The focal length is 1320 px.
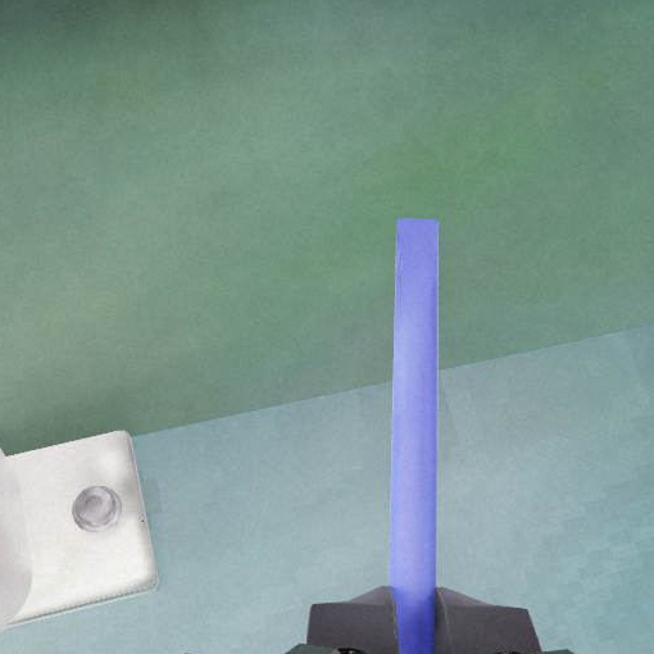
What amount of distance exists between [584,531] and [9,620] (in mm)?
136

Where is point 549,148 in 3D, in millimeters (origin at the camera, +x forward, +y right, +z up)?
(368, 62, 50)

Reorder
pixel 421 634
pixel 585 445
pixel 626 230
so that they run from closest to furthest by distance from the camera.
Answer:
pixel 421 634, pixel 585 445, pixel 626 230

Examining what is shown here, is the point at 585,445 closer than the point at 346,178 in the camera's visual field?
Yes

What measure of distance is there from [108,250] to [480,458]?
0.11m

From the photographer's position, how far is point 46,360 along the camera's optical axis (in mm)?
341

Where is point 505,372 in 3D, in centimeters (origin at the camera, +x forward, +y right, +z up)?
(33.6, 4.6, -1.2)

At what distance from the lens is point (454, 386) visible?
334 mm

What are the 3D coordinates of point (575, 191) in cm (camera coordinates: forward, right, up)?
(36.1, 6.8, 3.7)

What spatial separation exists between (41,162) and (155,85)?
0.04m

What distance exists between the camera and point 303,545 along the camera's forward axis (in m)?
0.32

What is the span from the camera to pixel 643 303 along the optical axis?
1.131 ft

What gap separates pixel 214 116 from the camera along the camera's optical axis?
37.5 centimetres

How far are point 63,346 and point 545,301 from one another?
4.96 inches

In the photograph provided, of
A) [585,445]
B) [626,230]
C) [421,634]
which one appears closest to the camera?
[421,634]

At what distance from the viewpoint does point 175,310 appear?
1.137ft

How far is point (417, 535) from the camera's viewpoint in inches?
8.93

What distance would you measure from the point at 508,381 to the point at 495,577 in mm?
52

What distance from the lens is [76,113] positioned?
1.234ft

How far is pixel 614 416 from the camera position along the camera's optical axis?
32.9 cm

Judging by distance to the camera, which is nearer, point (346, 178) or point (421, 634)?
point (421, 634)

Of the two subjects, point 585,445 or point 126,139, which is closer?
point 585,445

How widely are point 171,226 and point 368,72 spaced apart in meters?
0.07
